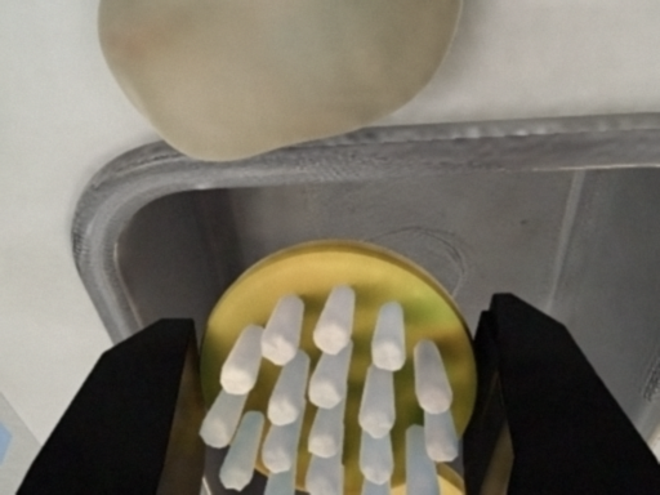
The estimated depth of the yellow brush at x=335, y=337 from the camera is 3 in.
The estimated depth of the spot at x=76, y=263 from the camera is 6 in.
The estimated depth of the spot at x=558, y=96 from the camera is 5 in.
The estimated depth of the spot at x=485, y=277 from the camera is 11 in.
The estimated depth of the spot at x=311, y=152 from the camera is 5 in.
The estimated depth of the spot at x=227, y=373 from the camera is 3 in.
